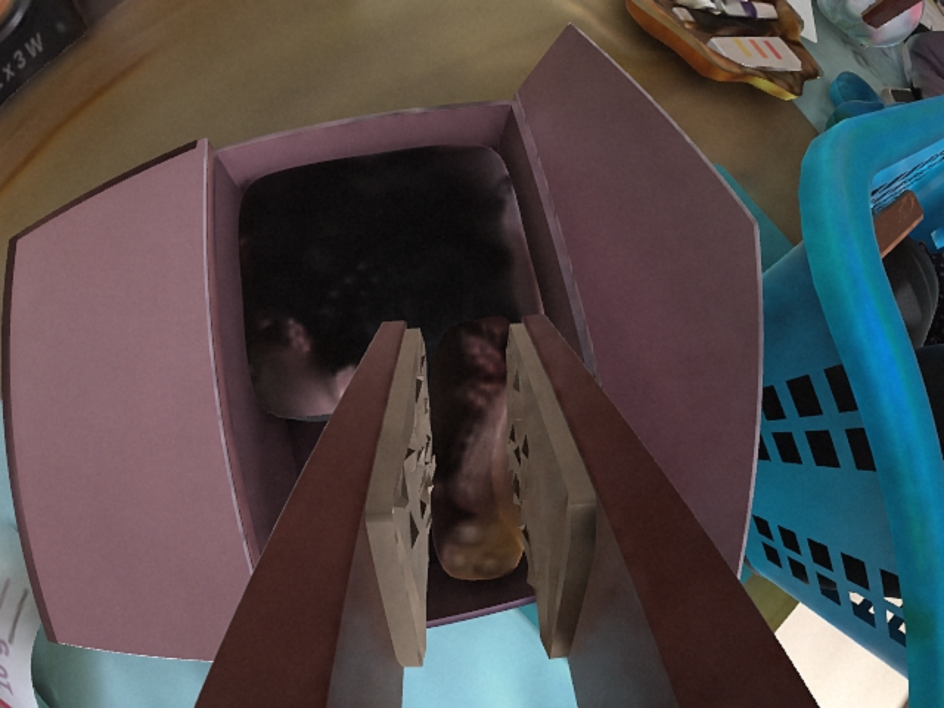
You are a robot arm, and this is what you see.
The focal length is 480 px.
point (369, 61) offset from fingertips	4.1 cm to the left, 8.7 cm up and 17.5 cm forward
TCP to point (269, 96) along tool axis	16.1 cm
lateral correction for point (269, 96)	Left
remaining stroke from the jaw tips to point (47, 407)	3.4 cm
